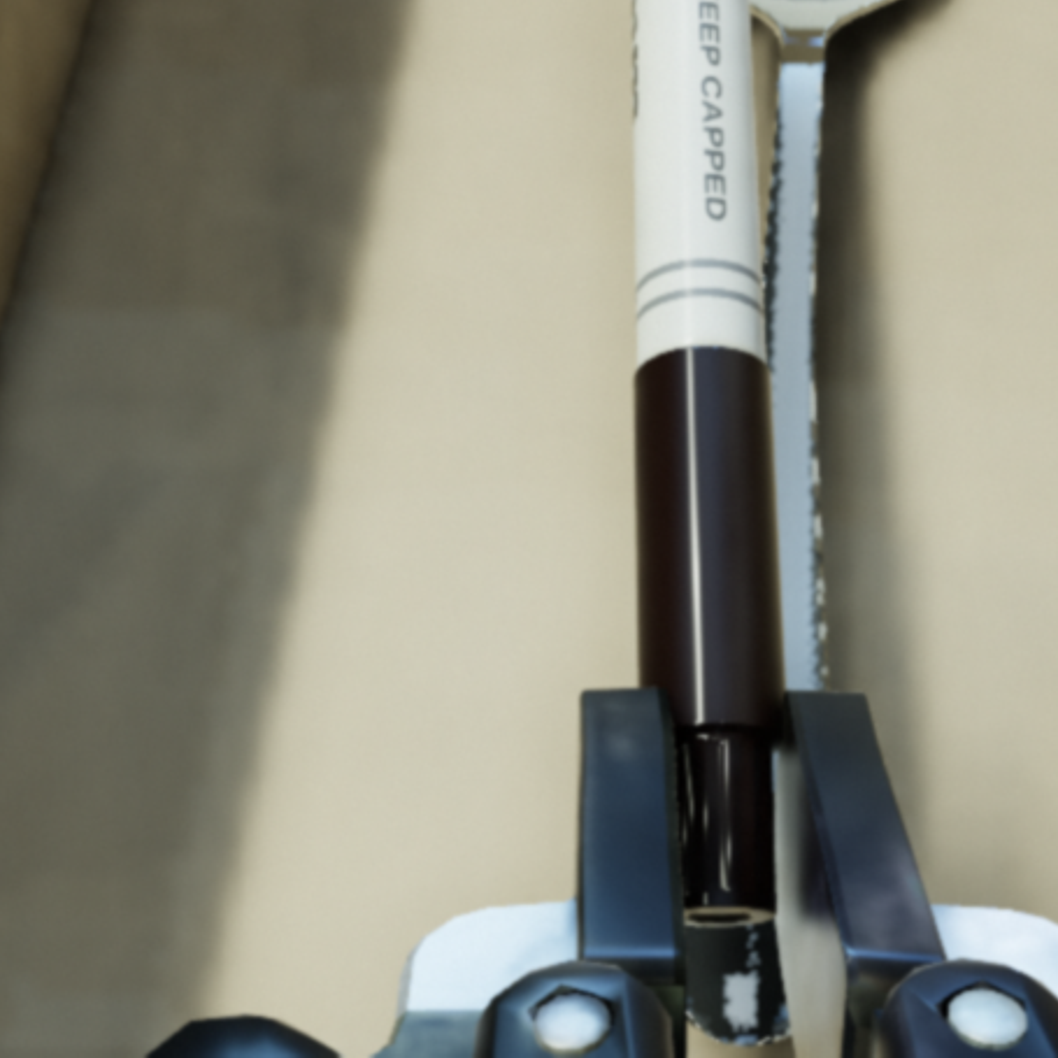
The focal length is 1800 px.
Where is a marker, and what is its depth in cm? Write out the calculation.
Pixel: (677, 259)
Endpoints: (634, 155), (755, 151)
Size in pixels = sqrt((755 - 634)^2 + (155 - 151)^2) = 121 px
Actual size: about 1.1 cm
Depth = focal length * actual size / size in pixels = 1800 * 1.1 / 121 = 16.4 cm
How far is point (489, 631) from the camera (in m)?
0.198
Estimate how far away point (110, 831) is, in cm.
19.2
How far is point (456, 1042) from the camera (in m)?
0.114
